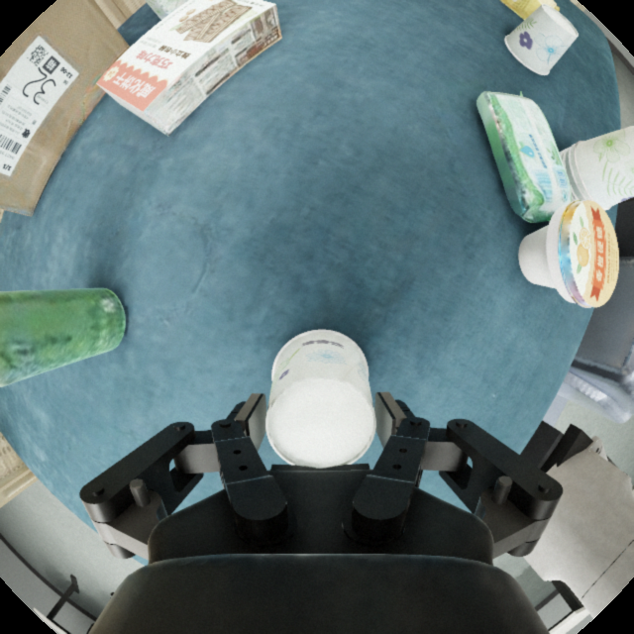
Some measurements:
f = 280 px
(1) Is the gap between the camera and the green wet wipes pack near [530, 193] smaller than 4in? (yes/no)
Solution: no
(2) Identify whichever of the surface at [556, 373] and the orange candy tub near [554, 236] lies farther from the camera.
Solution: the surface at [556, 373]
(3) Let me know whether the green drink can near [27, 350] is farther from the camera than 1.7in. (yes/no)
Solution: yes
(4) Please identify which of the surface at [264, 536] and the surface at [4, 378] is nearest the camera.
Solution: the surface at [264, 536]
